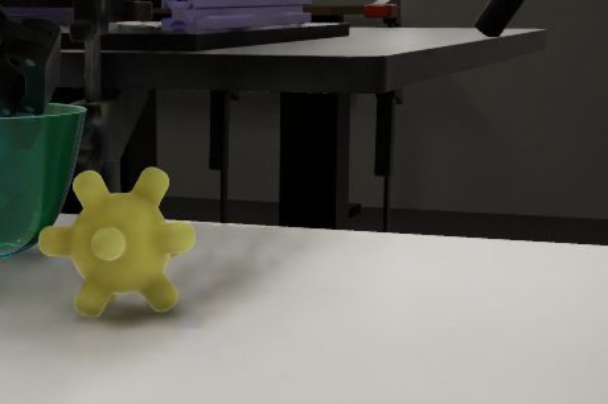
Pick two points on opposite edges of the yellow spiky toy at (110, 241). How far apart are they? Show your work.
Physical span ≈ 7.8 cm
Endpoints: (38, 246), (195, 237)
Apparent span = √((195 - 38)² + (246 - 237)²) = 157 px
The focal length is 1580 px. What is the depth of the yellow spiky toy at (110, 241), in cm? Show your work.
Distance = focal length × physical span / apparent span = 1580 × 7.8 / 157 = 78.5 cm
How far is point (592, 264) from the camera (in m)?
0.906
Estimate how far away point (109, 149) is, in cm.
113.6
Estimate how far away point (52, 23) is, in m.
0.865
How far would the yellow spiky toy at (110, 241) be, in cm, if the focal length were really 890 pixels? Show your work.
Distance = focal length × physical span / apparent span = 890 × 7.8 / 157 = 44.2 cm
